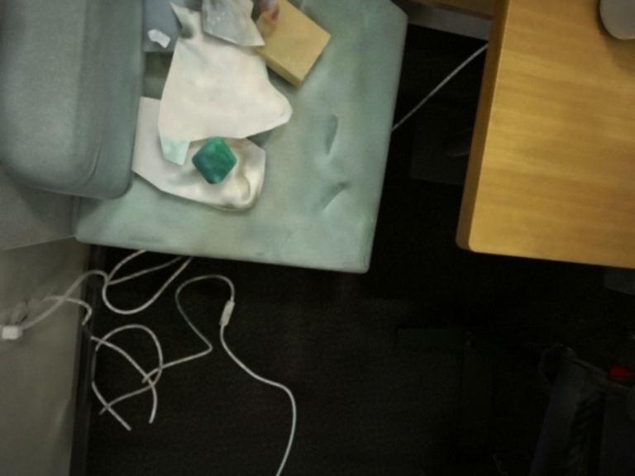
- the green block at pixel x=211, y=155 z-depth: 653 mm
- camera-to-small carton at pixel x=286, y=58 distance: 724 mm
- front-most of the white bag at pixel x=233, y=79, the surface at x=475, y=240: the surface at x=475, y=240
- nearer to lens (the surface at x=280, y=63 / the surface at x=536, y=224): the surface at x=536, y=224
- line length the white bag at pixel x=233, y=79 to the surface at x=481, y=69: 974 mm
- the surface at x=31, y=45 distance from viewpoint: 435 mm
